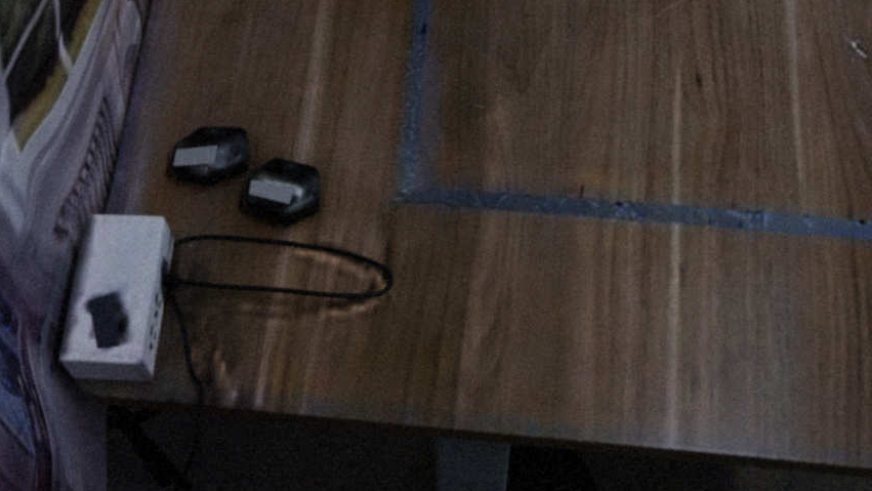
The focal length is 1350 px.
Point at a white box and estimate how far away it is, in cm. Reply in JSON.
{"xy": [98, 319], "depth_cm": 114.2}
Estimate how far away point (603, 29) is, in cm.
129.3
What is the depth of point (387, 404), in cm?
114.0
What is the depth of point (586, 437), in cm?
111.4
